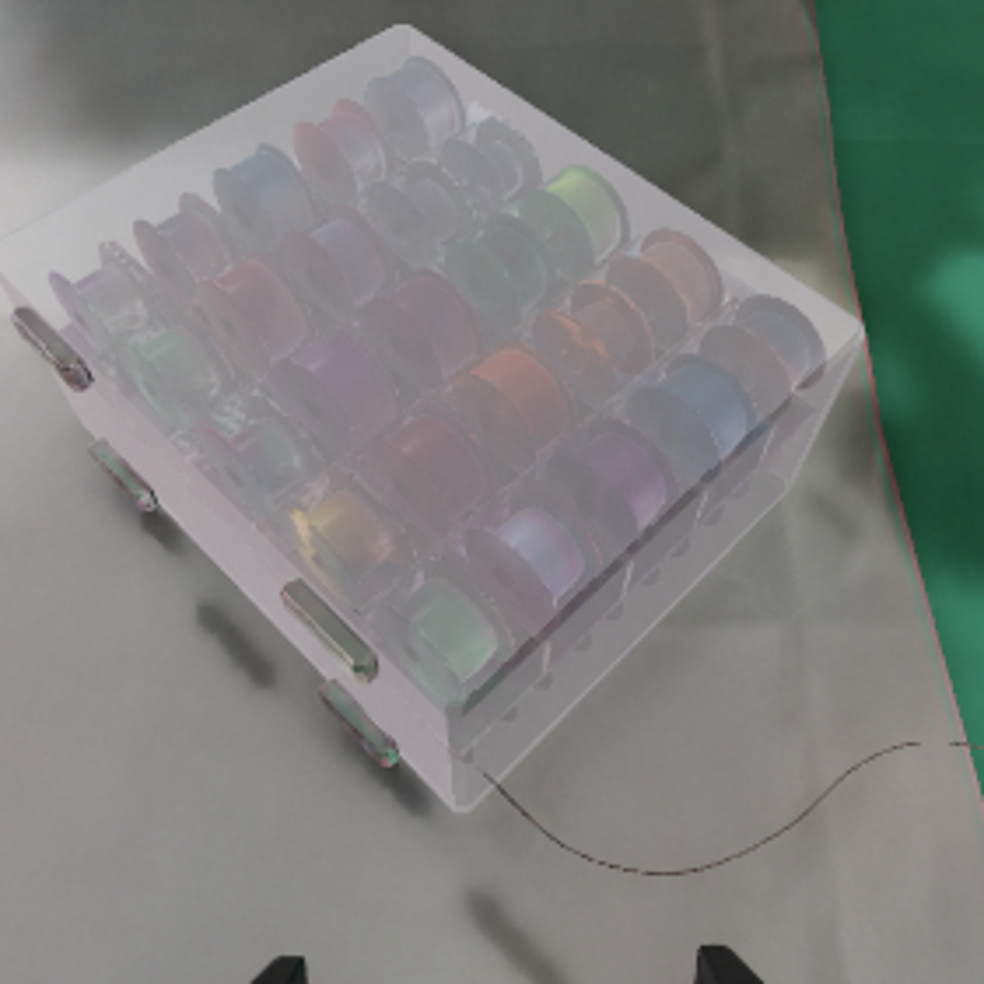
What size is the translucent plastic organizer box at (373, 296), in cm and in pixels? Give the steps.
Real size ≈ 12.5 cm
Edge pixels: (203, 126), (678, 601)
Size in pixels = √((678 − 203)² + (601 − 126)²) = 672 px
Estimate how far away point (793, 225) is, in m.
0.255
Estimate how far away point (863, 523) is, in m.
0.208
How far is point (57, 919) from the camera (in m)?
0.162
